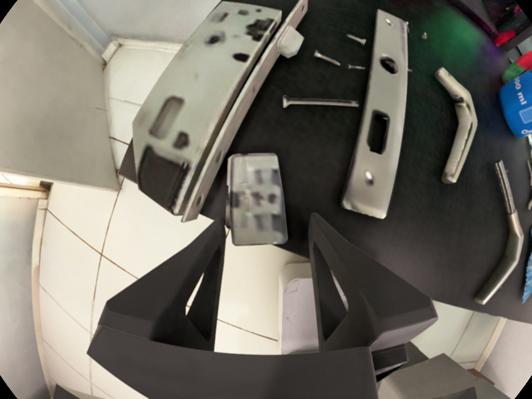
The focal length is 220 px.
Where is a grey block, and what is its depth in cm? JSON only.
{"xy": [247, 178], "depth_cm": 10.9}
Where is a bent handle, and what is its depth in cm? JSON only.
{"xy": [458, 151], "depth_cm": 11.5}
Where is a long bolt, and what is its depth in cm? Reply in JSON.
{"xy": [290, 101], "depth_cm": 12.1}
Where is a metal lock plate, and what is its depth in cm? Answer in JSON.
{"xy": [368, 174], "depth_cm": 11.7}
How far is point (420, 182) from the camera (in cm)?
12.5
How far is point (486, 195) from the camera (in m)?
0.125
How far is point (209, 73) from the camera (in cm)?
11.1
